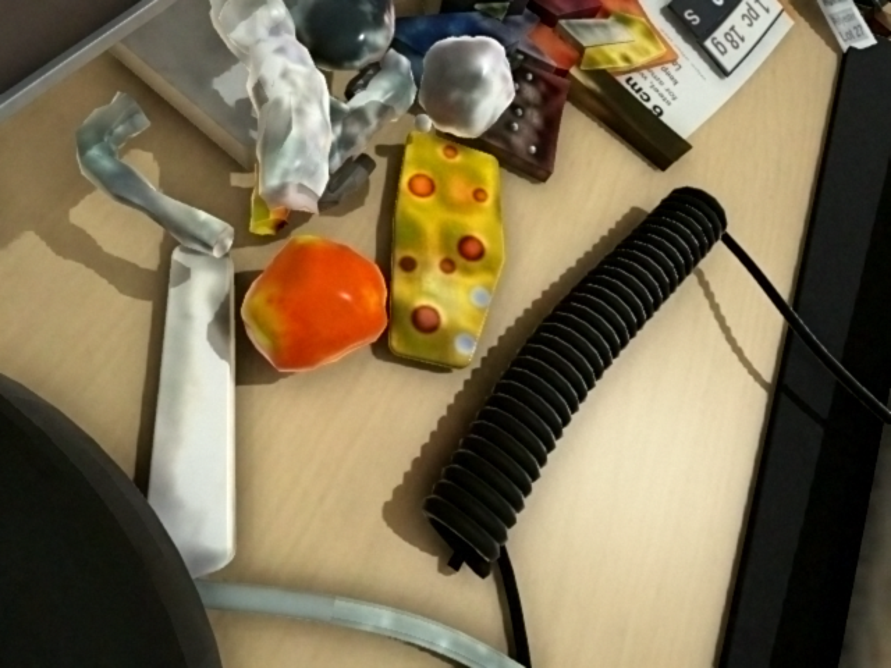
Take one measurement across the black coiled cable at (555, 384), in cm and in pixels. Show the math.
Real span ~ 15.3 cm
Edges: (446, 543), (693, 186)
Span in the image = sqrt((693 - 446)**2 + (543 - 186)**2) = 434 px
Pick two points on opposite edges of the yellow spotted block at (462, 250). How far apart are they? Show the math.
Real span ~ 3.9 cm
Edges: (392, 248), (503, 252)
Span in the image = sqrt((503 - 392)**2 + (252 - 248)**2) = 111 px
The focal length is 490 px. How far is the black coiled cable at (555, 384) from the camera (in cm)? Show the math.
Distance from the camera = focal length * real span / span in the image = 490 * 15.3 / 434 = 17.3 cm
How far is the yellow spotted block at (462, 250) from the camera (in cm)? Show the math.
Distance from the camera = focal length * real span / span in the image = 490 * 3.9 / 111 = 17.2 cm
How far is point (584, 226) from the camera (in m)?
0.194
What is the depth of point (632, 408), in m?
0.176
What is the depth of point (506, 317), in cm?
17.5
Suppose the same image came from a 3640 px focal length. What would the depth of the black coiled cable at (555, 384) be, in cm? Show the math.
Distance from the camera = focal length * real span / span in the image = 3640 * 15.3 / 434 = 128.3 cm
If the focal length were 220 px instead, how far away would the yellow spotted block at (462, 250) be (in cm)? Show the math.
Distance from the camera = focal length * real span / span in the image = 220 * 3.9 / 111 = 7.7 cm
